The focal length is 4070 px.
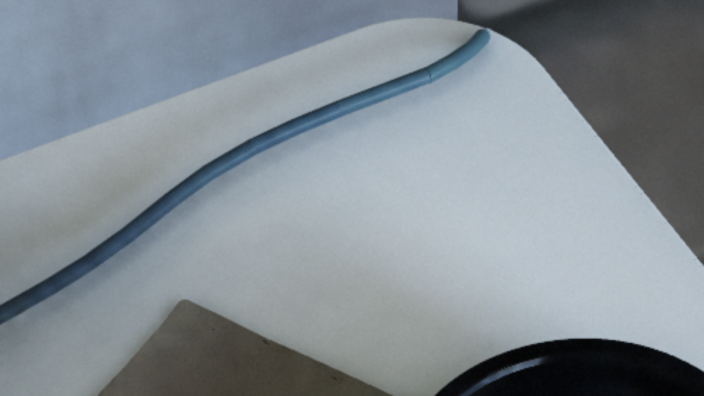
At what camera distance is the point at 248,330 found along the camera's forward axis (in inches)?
81.24

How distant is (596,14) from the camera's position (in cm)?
332.9

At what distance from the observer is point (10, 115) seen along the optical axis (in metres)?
3.01

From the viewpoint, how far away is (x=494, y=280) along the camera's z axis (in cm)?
209.2

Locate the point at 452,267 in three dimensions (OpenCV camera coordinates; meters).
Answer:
(0.052, 0.036, 2.098)

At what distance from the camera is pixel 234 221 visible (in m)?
2.12

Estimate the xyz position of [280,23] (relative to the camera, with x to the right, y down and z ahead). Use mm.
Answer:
(-54, -133, 3083)

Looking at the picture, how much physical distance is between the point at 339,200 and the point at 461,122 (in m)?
0.09

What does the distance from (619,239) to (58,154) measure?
30.1cm

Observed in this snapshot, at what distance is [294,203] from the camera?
2.13 metres

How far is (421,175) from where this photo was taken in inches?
84.45

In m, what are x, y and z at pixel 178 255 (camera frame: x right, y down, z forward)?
(-0.090, 0.030, 2.105)

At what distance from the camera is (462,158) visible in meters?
2.15

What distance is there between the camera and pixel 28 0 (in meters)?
2.94
